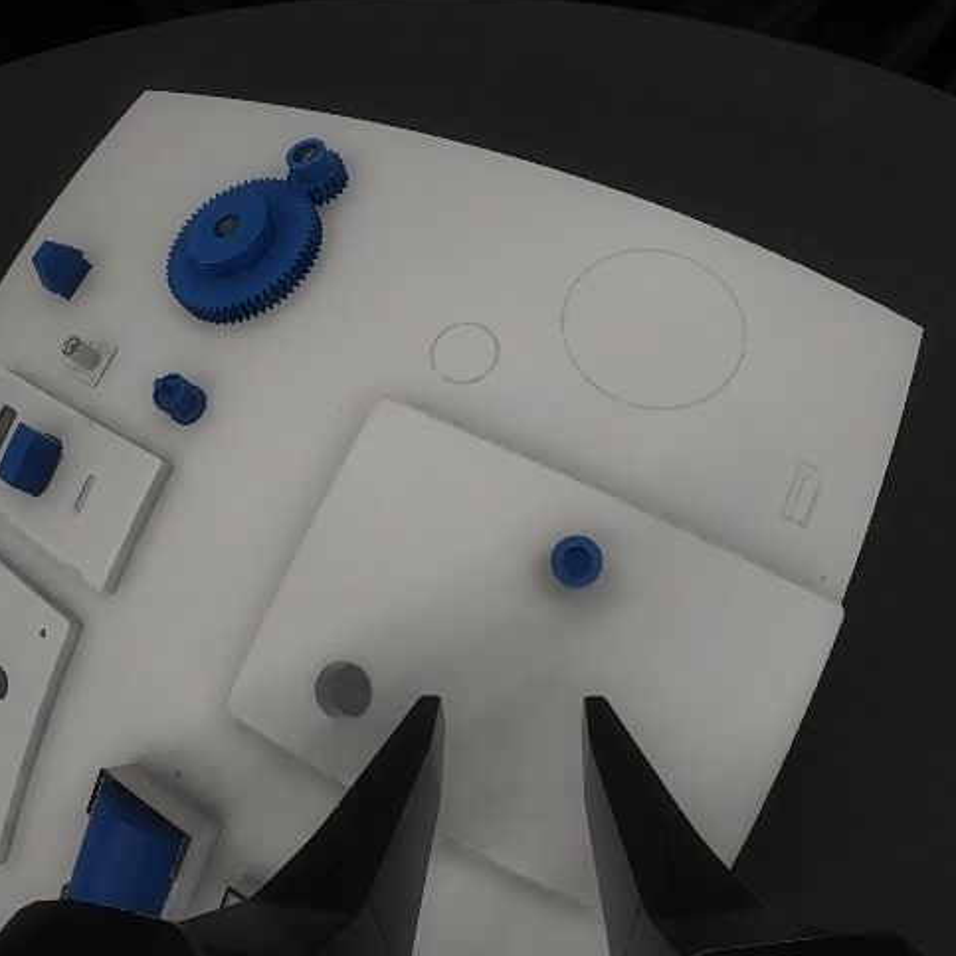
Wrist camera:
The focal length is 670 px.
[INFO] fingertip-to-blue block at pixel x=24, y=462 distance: 19.5 centimeters
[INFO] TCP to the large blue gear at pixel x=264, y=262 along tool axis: 13.9 centimeters
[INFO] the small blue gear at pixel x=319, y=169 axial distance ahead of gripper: 15.9 centimeters
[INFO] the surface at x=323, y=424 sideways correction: 6.4 centimeters left
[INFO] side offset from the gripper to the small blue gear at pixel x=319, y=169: 7.4 centimeters left
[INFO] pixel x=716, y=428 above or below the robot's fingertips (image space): above
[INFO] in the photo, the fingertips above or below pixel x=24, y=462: below
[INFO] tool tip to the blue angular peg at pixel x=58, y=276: 25.6 centimeters
